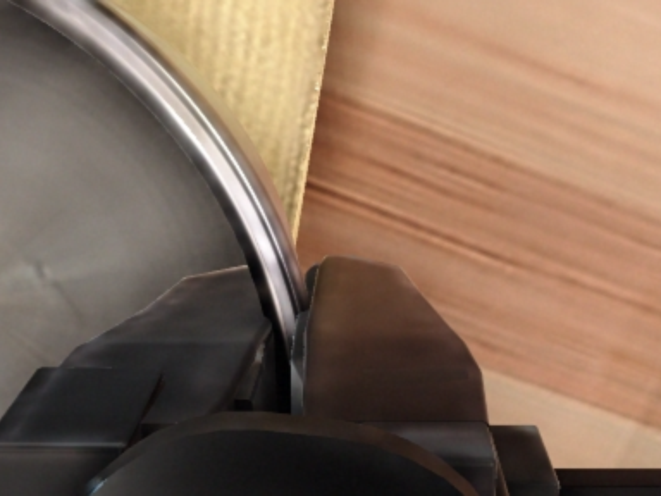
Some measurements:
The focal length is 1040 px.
Prompt: Does the camera see the spot at pixel 83,441 from a shorter distance than the spot at pixel 80,312? Write 1 for yes and 0 for no.
Response: 1

Prompt: Would you say the spot at pixel 186,68 is behind the spot at pixel 448,424, depth-wise, from the camera's view? Write 1 for yes and 0 for no.
Response: 1

Prompt: distance camera the spot at pixel 111,319
Round it.
Response: roughly 13 centimetres

Prompt: How far is it from the spot at pixel 83,441 over to the spot at pixel 111,319? Round it.
Response: roughly 6 centimetres

Prompt: Which of the spot at pixel 152,479 or the spot at pixel 7,267 is the shorter distance from the camera?
Response: the spot at pixel 152,479

Prompt: Between the spot at pixel 80,312 and the spot at pixel 448,424, how far is it? Round it.
Response: roughly 7 centimetres

Prompt: Please compute the straight-line distance between the spot at pixel 152,479 and the spot at pixel 7,267. Round it.
Response: roughly 8 centimetres

